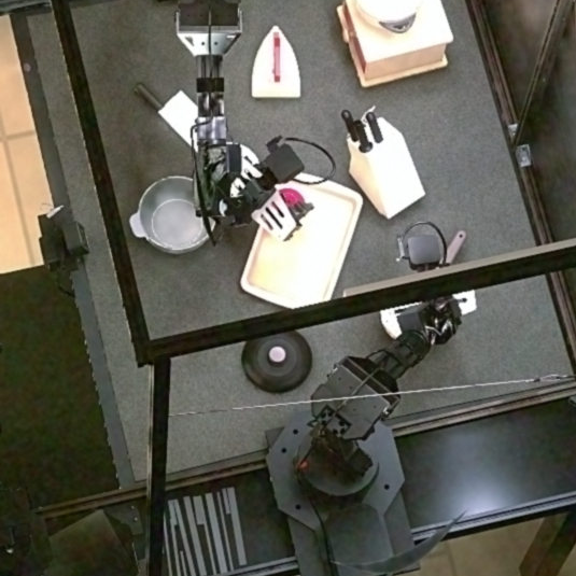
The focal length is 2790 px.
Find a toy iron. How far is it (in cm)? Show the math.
Position in the image: (277, 72)
Edge pixels: (276, 25), (276, 98)
Size in the image = 98 - 25 = 73 px
Actual size ≈ 12.4 cm
Depth = focal length · actual size / size in the image = 2790 · 12.4 / 73 = 473.9 cm
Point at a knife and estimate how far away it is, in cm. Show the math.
Position in the image: (182, 121)
Edge pixels: (162, 116), (185, 93)
Size in the image = √((185 - 162)² + (116 - 93)²) = 33 px
Actual size ≈ 5.4 cm
Depth = focal length · actual size / size in the image = 2790 · 5.4 / 33 = 456.5 cm
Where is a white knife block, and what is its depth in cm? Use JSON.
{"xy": [389, 160], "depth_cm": 446.8}
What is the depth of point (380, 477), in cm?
437.6
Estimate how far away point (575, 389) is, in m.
4.462
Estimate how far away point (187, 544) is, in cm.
435.7
